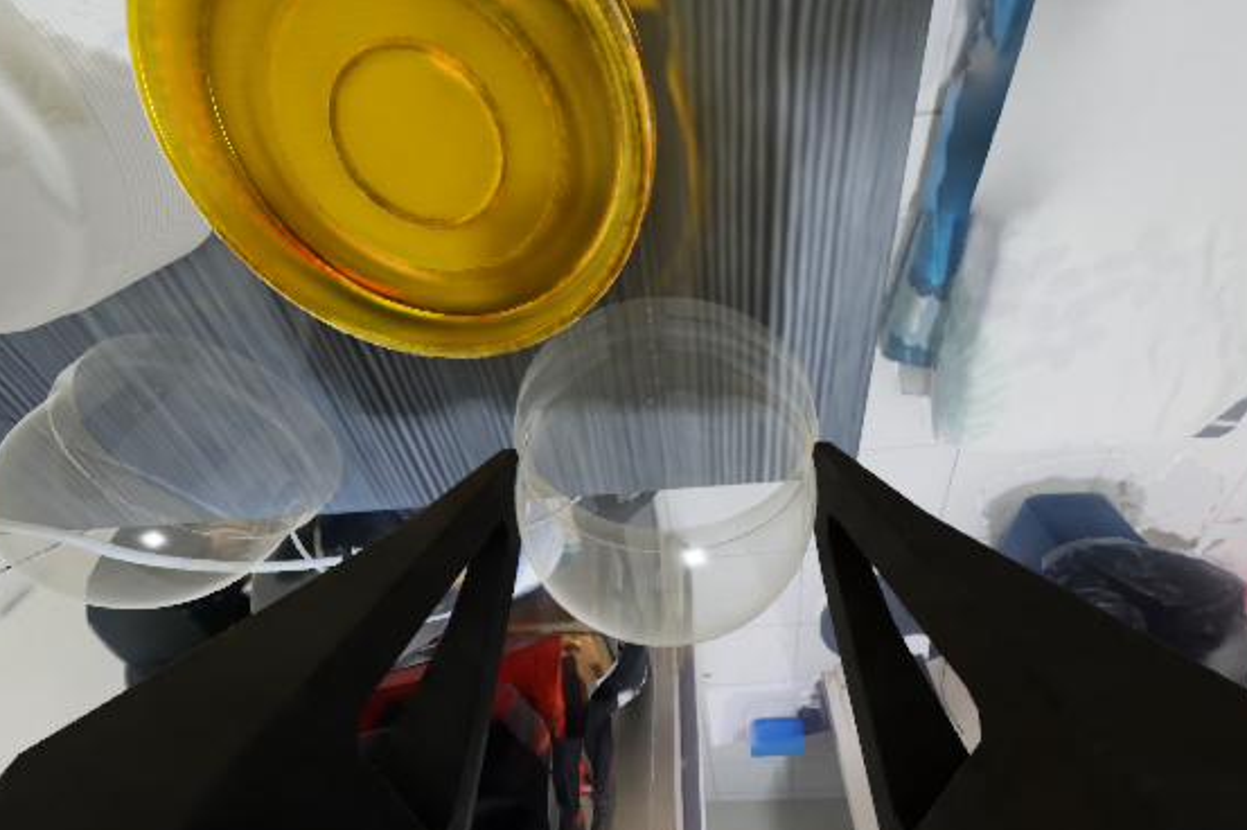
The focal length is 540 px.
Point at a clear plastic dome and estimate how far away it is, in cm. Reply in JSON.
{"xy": [664, 490], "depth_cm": 8.4}
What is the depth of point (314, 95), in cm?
7.3
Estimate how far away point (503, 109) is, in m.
0.074
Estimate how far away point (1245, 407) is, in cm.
81.4
